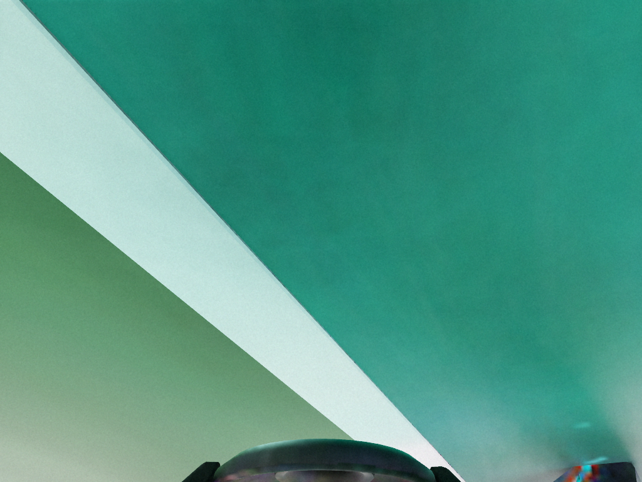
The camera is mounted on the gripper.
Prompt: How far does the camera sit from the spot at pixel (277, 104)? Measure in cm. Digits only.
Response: 10.8

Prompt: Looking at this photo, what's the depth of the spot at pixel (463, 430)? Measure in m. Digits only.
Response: 0.252

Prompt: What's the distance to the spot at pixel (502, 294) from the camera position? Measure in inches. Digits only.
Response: 6.4

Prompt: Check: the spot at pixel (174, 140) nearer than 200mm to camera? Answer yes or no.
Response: Yes

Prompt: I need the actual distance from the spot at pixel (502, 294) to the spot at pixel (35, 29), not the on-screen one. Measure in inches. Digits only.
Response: 5.1

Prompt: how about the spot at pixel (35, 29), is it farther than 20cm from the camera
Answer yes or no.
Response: No

